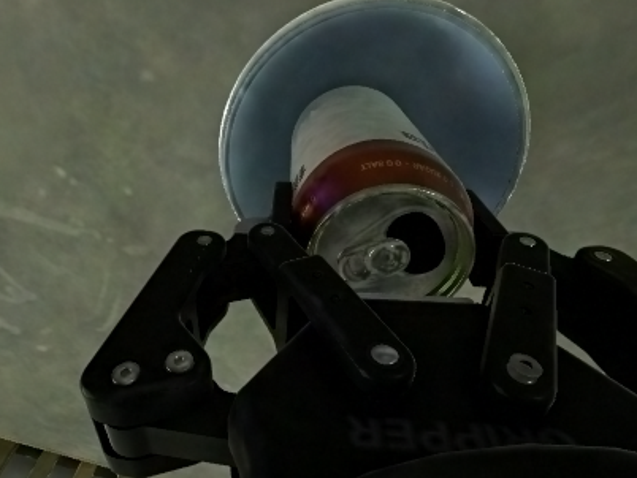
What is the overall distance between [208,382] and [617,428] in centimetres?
7.4

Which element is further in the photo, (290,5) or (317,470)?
(290,5)

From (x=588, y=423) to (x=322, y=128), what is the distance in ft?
0.420

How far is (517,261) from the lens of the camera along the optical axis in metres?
0.115

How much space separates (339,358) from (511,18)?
0.254 meters

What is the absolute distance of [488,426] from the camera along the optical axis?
0.074 meters

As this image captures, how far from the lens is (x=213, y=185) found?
0.302 m

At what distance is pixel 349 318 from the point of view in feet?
0.277

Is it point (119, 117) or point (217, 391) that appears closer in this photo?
point (217, 391)

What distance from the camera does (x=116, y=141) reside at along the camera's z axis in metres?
0.280

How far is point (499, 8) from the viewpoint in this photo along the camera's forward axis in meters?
0.245

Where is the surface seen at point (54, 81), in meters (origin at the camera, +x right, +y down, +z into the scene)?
(-0.183, -0.109, 0.256)

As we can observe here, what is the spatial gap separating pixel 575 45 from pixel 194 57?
0.781ft

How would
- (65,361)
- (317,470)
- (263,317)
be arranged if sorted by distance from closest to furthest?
(317,470)
(263,317)
(65,361)

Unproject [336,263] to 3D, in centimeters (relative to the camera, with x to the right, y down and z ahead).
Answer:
(0.5, 0.8, 13.7)

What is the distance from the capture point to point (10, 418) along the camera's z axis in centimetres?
46.5

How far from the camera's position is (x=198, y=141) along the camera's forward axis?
0.282 meters
